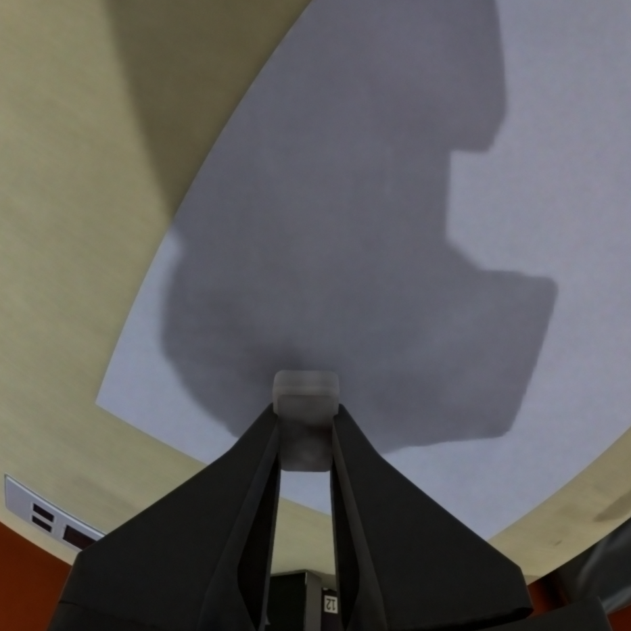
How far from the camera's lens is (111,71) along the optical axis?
0.09 meters

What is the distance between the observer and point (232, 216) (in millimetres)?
103

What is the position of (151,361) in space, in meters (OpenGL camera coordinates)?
(-0.058, -0.017, -0.128)

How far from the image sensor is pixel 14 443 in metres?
0.16

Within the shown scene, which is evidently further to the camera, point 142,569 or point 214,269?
point 214,269

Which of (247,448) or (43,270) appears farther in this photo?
(43,270)

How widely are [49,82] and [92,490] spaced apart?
0.20 m

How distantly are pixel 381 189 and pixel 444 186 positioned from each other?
0.02 metres

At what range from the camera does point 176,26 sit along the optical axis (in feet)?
0.26

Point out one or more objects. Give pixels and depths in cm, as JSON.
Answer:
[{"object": "small eraser", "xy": [316, 390], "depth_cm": 9.5}, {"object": "silver socket strip", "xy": [51, 525], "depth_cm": 20.4}]

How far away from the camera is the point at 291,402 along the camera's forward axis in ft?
0.31

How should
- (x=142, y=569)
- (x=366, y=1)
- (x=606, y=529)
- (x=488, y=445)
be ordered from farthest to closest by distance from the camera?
(x=606, y=529)
(x=488, y=445)
(x=366, y=1)
(x=142, y=569)

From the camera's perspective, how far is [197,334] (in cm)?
12.2

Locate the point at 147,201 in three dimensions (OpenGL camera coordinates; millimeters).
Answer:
(-50, 33, -104)

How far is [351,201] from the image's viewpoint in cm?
10.1

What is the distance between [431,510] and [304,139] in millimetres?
88

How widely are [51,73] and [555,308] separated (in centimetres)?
18.2

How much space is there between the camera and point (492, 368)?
0.13 metres
